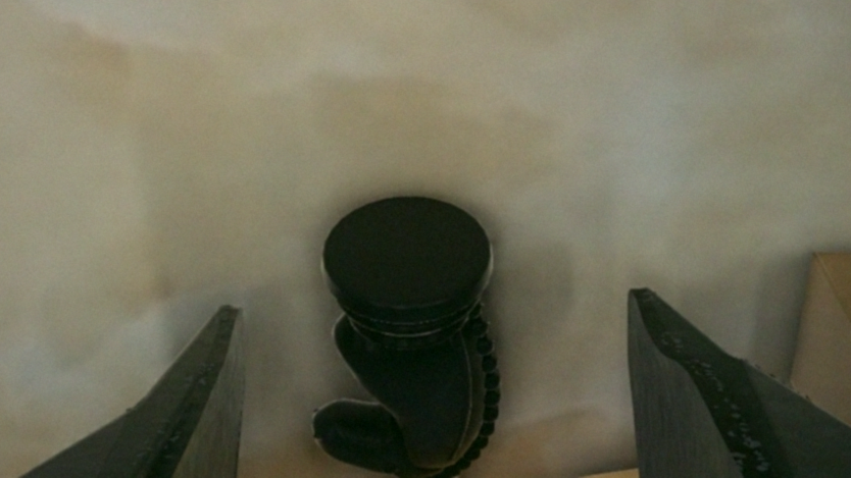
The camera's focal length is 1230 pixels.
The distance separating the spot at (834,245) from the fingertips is 59 millimeters.
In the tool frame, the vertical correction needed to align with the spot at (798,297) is 10 millimeters up.
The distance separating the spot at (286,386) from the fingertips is 28 millimeters.
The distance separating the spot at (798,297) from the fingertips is 54 millimeters.
